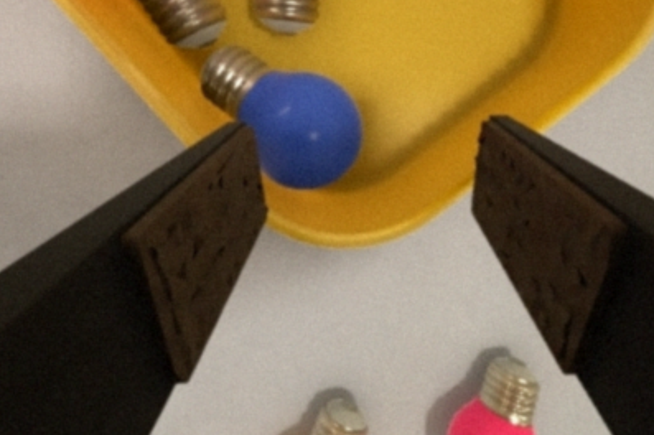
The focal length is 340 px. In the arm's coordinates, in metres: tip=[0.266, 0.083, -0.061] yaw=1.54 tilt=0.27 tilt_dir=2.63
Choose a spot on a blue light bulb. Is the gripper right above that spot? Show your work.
Blue light bulb: pixel (328, 140)
Going straight down, the gripper lands at: (353, 152)
Offset right in the picture ≈ -0.009 m
Offset up in the picture ≈ 0.005 m
Picture right, in the arm's axes = (cos(yaw), sin(yaw)) = (cos(1.54), sin(1.54)) = (0.031, 1.000)
Picture up, in the arm's axes = (-sin(yaw), cos(yaw)) = (-1.000, 0.031)
Move = offset right * picture right + offset up * picture up = -0.009 * (0.031, 1.000) + 0.005 * (-1.000, 0.031) = (-0.005, -0.009) m
Goal = tip + move = (0.266, 0.083) + (-0.005, -0.009) = (0.261, 0.074) m
Distance to move = sqrt((-0.005)^2 + (-0.009)^2) = 0.010 m
Lined up (within 0.02 m)? 0.010 < 0.02, so yes
